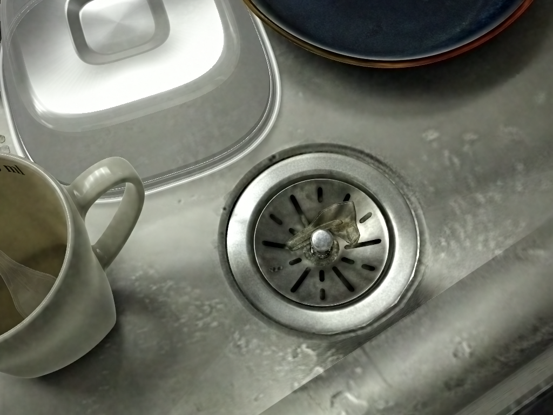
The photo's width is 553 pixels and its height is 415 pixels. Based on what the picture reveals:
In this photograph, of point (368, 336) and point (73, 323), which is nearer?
point (73, 323)

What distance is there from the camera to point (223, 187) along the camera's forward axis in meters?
0.40

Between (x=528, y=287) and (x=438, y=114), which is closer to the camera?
(x=528, y=287)

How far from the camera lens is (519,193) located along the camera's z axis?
1.277 feet

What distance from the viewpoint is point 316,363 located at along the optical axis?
1.173 feet

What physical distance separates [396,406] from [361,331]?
47 mm

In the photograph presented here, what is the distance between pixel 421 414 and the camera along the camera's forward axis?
0.33m

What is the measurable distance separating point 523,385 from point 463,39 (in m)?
0.23

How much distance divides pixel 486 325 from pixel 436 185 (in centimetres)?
9.0

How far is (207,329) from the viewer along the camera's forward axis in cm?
37.1

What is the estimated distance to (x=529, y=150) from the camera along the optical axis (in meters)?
0.40

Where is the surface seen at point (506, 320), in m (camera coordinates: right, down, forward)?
(0.124, 0.061, 0.352)

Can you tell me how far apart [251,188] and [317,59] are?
0.331ft

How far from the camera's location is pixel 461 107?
0.41 m

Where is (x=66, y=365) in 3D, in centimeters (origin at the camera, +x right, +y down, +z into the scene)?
(-11.5, 8.6, 35.5)

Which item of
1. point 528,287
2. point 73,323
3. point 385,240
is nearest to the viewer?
point 73,323

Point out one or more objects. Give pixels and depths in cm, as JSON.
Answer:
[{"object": "sink strainer", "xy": [329, 236], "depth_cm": 39.4}]

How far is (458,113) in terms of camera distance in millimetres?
413
